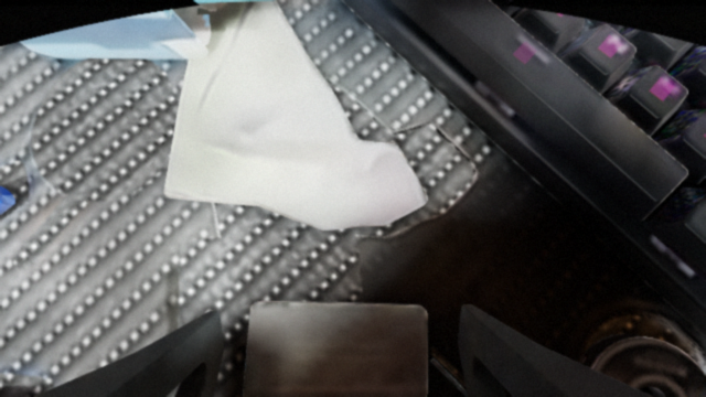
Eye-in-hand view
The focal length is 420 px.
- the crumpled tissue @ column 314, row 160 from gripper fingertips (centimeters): 5.4
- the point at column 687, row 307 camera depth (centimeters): 12.9
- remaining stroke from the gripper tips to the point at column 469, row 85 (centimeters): 4.1
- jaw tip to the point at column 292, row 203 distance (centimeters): 4.1
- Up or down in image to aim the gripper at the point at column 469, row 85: up
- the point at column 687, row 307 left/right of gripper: right
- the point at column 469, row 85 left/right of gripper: right
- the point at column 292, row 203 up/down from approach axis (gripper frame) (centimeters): up by 2.9
